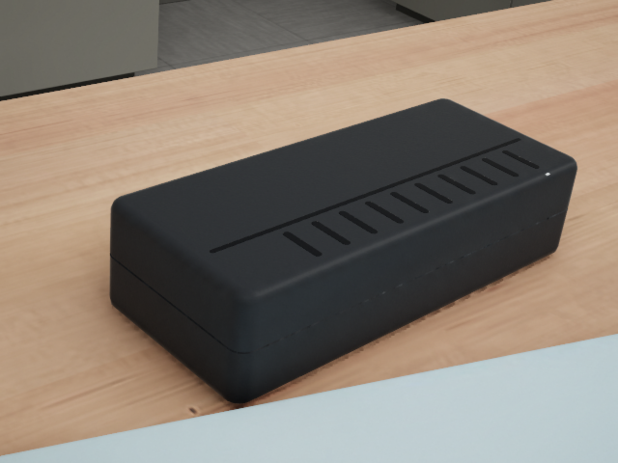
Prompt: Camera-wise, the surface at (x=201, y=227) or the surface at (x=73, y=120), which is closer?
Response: The surface at (x=201, y=227).

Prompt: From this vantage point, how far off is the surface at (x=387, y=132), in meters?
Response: About 0.299 m.

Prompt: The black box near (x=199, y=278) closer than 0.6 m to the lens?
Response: Yes.

